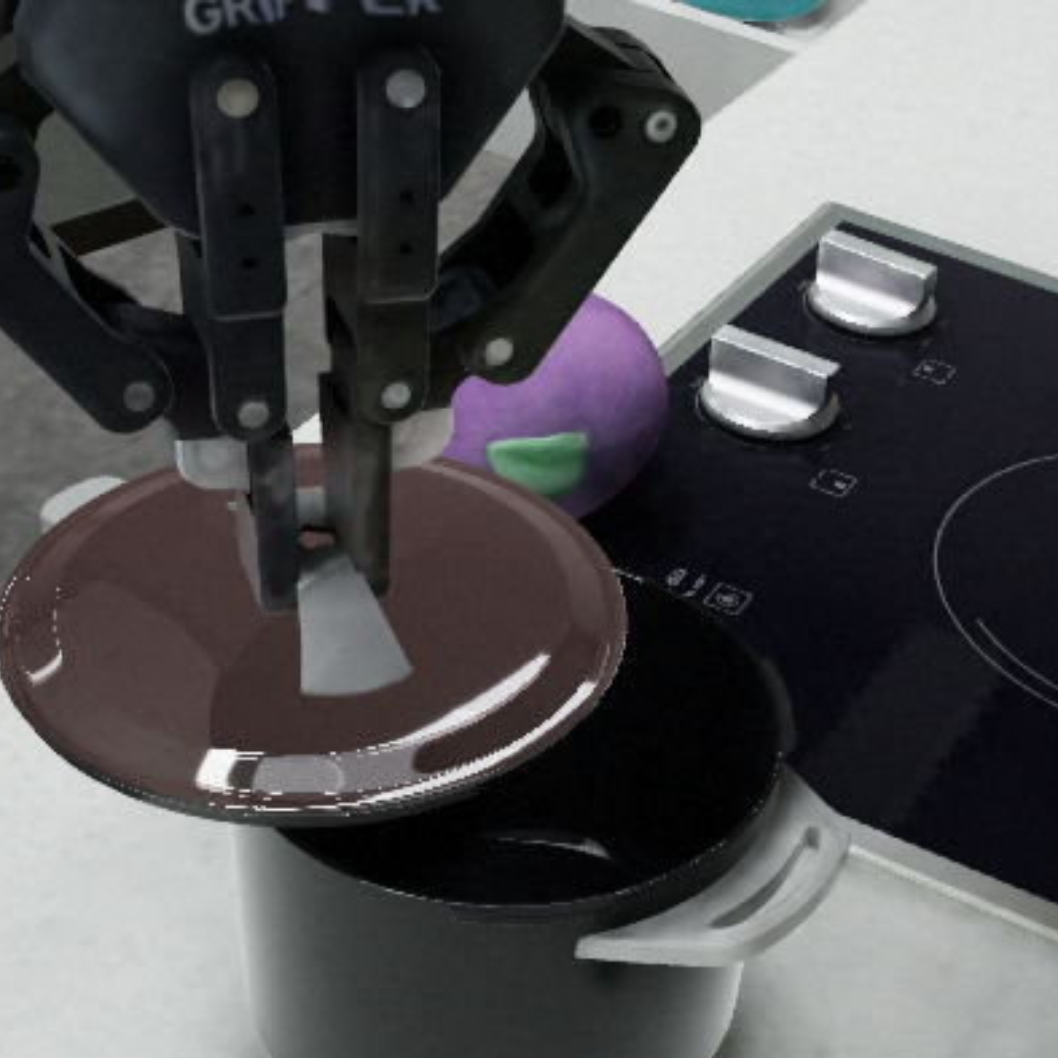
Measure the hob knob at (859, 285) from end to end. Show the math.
Real size ≈ 4.1 cm
Edge pixels: (816, 270), (933, 313)
Apparent size = sqrt((933 - 816)^2 + (313 - 270)^2) = 125 px
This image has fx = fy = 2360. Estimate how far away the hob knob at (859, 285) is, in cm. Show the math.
Distance = focal length * real size / apparent size = 2360 * 4.1 / 125 = 77.4 cm
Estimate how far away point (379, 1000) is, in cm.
45.7
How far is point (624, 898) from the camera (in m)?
0.444
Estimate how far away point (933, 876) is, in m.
0.568
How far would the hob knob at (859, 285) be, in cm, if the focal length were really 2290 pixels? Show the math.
Distance = focal length * real size / apparent size = 2290 * 4.1 / 125 = 75.1 cm
